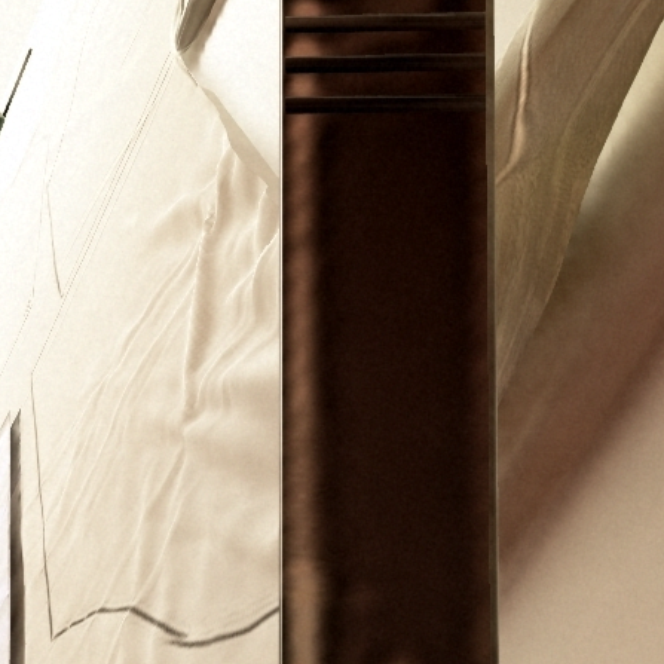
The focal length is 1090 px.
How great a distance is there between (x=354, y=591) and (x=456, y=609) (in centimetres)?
1.1

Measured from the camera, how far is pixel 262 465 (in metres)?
0.53

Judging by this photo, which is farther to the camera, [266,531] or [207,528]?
[207,528]

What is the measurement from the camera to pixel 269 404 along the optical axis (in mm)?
531

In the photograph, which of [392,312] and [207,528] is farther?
[207,528]

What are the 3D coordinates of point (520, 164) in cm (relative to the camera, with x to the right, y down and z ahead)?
(6.3, -5.6, 36.0)

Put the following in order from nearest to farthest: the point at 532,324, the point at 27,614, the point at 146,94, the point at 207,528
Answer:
1. the point at 532,324
2. the point at 207,528
3. the point at 27,614
4. the point at 146,94

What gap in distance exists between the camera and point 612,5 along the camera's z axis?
13.81 inches

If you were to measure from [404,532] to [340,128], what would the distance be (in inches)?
1.79

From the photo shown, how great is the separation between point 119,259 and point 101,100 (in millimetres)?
418

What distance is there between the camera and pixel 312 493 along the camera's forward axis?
0.397 ft

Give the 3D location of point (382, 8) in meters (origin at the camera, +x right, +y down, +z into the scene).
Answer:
(0.006, -0.036, 0.124)

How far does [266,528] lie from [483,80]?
0.40m

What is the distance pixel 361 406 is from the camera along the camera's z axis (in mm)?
121

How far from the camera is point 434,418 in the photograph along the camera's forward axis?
12.0 centimetres

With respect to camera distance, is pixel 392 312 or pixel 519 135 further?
pixel 519 135

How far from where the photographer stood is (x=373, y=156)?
0.402 ft

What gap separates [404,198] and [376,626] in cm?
4.7

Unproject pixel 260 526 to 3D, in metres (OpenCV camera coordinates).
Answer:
(-0.033, 0.091, 0.512)

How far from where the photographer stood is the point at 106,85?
1309 mm

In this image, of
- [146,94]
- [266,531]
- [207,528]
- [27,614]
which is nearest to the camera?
[266,531]

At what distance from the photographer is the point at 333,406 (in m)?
0.12

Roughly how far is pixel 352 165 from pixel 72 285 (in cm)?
100.2
